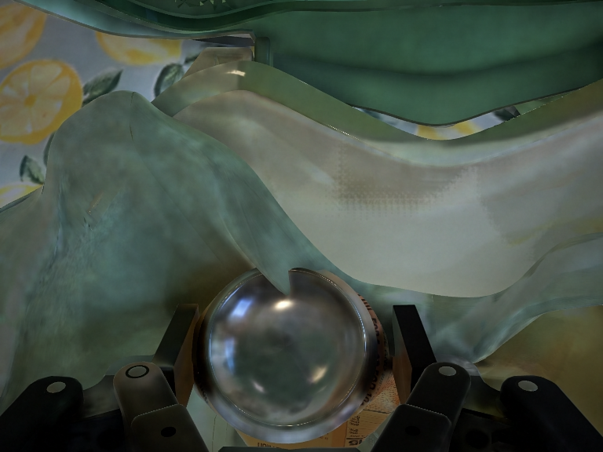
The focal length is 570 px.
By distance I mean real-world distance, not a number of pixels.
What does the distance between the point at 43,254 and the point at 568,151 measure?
0.530 ft

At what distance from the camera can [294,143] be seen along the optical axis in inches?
7.47

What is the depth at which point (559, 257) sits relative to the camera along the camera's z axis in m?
0.177

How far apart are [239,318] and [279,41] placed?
8.8cm

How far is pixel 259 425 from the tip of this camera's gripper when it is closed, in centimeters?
4.3

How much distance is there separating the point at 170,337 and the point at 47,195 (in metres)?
0.056

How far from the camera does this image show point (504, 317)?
7.01 inches

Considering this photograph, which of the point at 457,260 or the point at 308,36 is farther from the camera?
the point at 457,260

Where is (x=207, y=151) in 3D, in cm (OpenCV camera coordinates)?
(-2.7, -2.1, 16.3)

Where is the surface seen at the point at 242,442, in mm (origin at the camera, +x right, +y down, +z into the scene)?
(-36, 131, 345)

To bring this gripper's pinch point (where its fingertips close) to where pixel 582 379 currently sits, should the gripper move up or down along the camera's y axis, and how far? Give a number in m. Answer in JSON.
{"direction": "down", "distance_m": 0.042}

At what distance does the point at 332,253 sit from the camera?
11.39 inches

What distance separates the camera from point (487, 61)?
6.95 inches

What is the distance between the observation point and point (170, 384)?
0.507ft

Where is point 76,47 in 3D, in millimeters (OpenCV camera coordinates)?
(-184, -146, 467)

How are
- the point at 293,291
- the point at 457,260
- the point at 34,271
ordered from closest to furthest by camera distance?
1. the point at 34,271
2. the point at 293,291
3. the point at 457,260

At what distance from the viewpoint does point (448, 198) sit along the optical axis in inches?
7.70

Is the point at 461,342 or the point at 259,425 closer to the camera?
the point at 259,425

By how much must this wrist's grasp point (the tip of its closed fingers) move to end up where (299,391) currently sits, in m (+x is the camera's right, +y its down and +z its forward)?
(0.002, 0.016, -0.026)

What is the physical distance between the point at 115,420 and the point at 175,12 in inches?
4.44

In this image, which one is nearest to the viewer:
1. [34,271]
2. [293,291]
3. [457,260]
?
[34,271]

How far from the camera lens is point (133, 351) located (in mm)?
204

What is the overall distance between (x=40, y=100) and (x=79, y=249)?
33.4 cm

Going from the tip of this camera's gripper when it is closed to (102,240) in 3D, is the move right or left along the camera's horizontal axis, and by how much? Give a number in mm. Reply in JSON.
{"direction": "left", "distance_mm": 59}

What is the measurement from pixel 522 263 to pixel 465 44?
0.154m

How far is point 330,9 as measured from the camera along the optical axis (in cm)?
15.9

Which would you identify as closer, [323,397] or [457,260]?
[323,397]
